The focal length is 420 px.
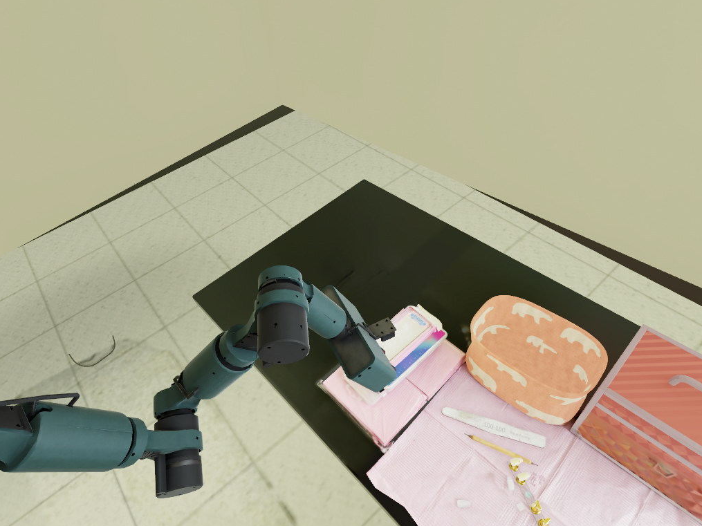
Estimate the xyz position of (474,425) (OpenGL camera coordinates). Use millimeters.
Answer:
(219, -289, -751)

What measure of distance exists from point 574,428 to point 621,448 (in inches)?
2.87

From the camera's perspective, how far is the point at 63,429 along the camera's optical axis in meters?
0.425

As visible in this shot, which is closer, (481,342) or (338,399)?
(338,399)

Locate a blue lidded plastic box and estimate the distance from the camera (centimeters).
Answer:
(408, 361), 78.5 centimeters

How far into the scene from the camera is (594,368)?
708mm

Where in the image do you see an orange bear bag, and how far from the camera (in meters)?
(556, 364), 0.808 meters

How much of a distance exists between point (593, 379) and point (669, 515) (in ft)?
0.703

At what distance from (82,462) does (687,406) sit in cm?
75.8

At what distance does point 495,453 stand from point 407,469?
151 mm

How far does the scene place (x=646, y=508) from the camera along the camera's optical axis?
0.643 m

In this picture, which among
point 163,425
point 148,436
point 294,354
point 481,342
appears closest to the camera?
point 294,354

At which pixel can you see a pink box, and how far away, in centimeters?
(436, 323), 81.9 centimeters

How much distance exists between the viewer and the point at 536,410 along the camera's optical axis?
0.721 metres

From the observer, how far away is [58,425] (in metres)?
0.422

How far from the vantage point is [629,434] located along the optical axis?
2.047 feet

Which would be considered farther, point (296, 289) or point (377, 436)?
point (377, 436)

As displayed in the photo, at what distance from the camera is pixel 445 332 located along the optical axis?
0.819 meters

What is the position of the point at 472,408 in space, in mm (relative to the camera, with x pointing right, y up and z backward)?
(221, -267, -776)

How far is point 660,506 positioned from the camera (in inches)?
25.26
